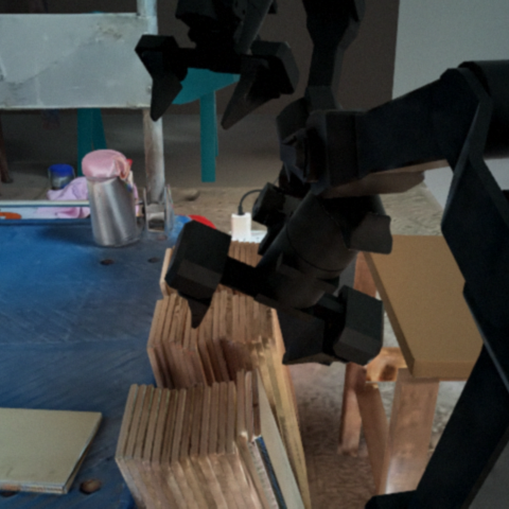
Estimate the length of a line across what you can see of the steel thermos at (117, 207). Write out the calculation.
Physical span ≈ 7.1 cm
Opposite edges: (90, 211), (135, 206)
Span in the image = √((135 − 90)² + (211 − 206)²) = 45 px
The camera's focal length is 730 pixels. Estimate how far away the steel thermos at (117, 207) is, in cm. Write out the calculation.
Depth = focal length × physical span / span in the image = 730 × 7.1 / 45 = 115.2 cm
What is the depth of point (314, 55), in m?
1.102
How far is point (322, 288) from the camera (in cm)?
55.2
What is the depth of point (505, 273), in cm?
23.0
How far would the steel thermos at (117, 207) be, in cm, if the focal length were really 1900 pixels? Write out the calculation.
Depth = focal length × physical span / span in the image = 1900 × 7.1 / 45 = 299.8 cm
